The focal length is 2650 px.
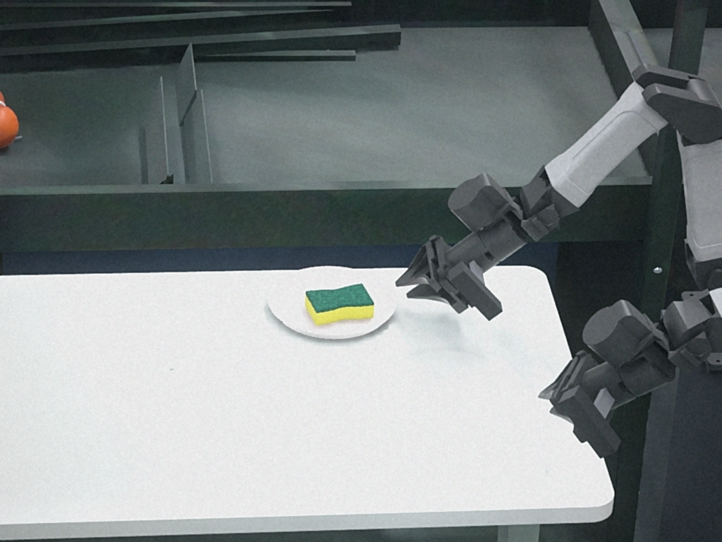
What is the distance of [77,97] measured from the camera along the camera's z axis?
4550mm

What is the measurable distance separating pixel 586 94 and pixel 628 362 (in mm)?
1439

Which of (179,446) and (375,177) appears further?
(375,177)

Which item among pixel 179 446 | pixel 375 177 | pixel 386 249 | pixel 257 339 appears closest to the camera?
pixel 179 446

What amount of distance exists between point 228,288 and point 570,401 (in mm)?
805

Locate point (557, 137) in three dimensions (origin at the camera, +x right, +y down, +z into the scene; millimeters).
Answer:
(334, -227, 4500)

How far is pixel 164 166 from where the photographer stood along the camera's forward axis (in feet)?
13.82

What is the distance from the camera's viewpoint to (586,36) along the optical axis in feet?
15.86

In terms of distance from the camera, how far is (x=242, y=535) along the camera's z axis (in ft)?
15.19

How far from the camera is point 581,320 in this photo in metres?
4.86

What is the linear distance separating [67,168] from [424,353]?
0.86 meters

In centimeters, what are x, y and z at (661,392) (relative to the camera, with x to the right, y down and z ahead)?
(45.0, 18.2, 396.0)

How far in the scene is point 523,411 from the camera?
11.979 ft

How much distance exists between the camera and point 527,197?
373.0 cm

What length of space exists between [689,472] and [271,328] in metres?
0.67

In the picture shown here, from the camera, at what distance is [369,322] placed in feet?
12.54

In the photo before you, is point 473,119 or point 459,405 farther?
point 473,119

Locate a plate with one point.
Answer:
(295, 317)
